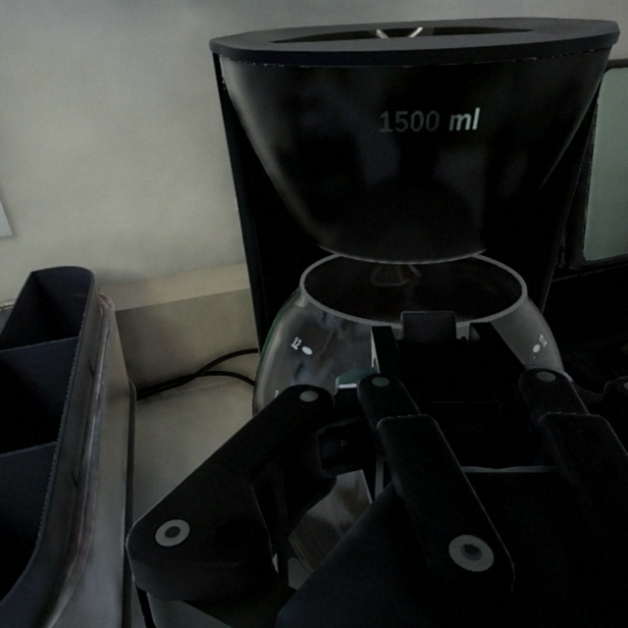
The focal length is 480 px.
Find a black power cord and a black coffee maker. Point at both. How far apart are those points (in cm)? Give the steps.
Black power cord: pixel (143, 392), depth ≈ 47.1 cm
Black coffee maker: pixel (468, 114), depth ≈ 17.1 cm
Gap across the image ≈ 26.5 cm
Depth gap = 47.1 − 17.1 = 30.0 cm
Total distance = √(gap across the image² + depth gap²) = √(26.5² + 30.0²) = 40.0 cm
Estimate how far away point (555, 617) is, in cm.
6.6
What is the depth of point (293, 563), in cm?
28.3
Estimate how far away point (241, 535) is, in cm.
8.3
